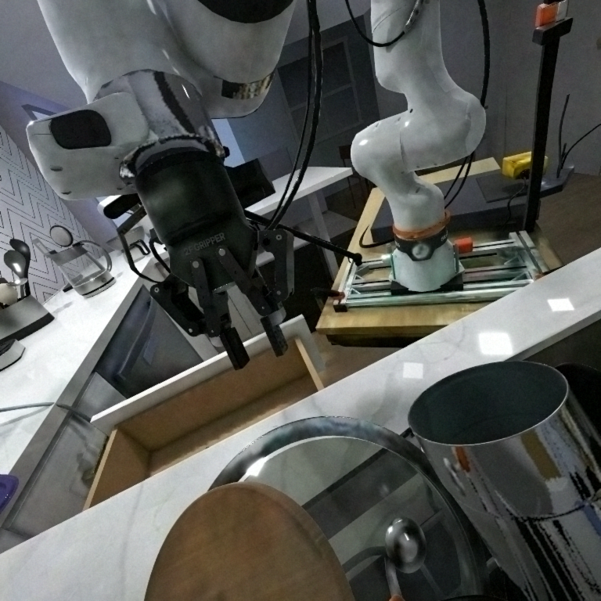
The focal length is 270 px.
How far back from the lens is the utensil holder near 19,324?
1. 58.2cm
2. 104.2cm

2

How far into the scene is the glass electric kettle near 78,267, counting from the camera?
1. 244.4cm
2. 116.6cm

2

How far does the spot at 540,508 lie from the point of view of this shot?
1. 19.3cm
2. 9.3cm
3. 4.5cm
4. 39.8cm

2

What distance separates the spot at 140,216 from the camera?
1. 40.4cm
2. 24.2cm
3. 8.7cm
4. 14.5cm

2

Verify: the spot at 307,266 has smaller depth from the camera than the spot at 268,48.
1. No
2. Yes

1

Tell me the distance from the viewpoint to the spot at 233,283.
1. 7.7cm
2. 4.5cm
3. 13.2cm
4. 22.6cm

4

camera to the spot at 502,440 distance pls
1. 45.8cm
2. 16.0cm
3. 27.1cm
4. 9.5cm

4

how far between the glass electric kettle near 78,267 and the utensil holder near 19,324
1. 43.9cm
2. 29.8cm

2

